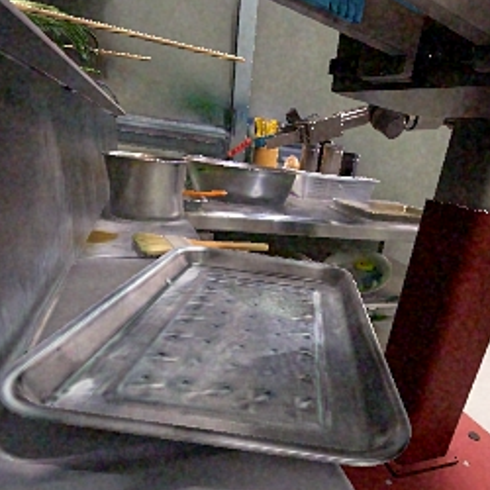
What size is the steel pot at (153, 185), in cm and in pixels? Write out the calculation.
Actual span ≈ 10.4 cm
Edges: (139, 221), (146, 154)
Span in the image = √((146 − 139)² + (221 − 154)²) = 67 px
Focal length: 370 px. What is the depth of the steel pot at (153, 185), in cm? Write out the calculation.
Depth = focal length × actual span ÷ span in the image = 370 × 10.4 ÷ 67 = 57.4 cm
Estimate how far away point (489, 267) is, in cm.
61.5
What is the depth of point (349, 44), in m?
0.19
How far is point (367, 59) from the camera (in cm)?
16.8
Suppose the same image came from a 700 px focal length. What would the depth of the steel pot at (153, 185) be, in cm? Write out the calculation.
Depth = focal length × actual span ÷ span in the image = 700 × 10.4 ÷ 67 = 108.7 cm
